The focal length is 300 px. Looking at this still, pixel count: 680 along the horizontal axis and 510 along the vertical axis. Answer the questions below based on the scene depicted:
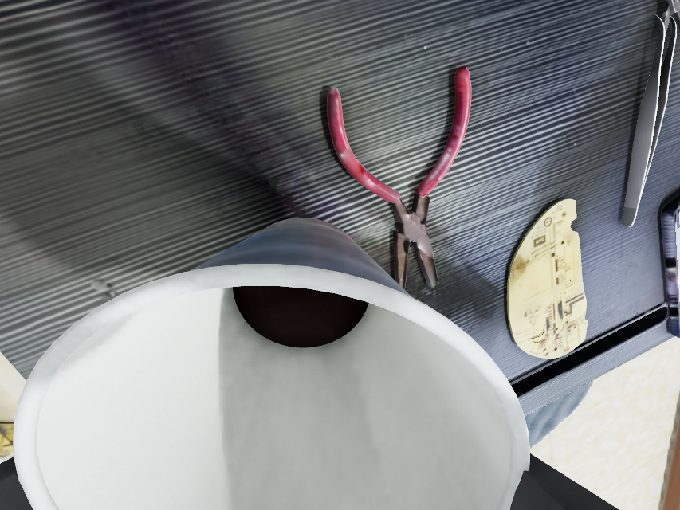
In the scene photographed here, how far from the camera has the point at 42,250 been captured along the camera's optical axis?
0.414ft

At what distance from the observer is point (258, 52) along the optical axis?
13.2 cm

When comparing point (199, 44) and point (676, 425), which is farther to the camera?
point (676, 425)

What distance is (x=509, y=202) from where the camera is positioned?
201 mm

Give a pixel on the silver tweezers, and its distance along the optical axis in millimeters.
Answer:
(642, 167), 218 millimeters

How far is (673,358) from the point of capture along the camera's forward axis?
0.86 meters

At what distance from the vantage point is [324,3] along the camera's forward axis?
0.14m

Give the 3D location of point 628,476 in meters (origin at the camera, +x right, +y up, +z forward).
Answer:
(0.909, -0.702, 1.004)

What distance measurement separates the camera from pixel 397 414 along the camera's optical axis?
0.274 ft

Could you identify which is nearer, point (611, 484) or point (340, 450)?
point (340, 450)

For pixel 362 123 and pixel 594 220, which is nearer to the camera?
pixel 362 123

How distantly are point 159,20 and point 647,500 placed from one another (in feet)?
5.86

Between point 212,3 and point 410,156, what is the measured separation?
11.6 centimetres

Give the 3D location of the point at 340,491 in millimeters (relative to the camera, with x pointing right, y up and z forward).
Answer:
(0, -62, 78)

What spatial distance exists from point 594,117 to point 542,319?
14.4 cm

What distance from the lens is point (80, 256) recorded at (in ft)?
0.43

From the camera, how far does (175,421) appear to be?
0.07m

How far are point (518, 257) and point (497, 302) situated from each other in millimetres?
36

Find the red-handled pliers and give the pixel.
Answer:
[418, 227]
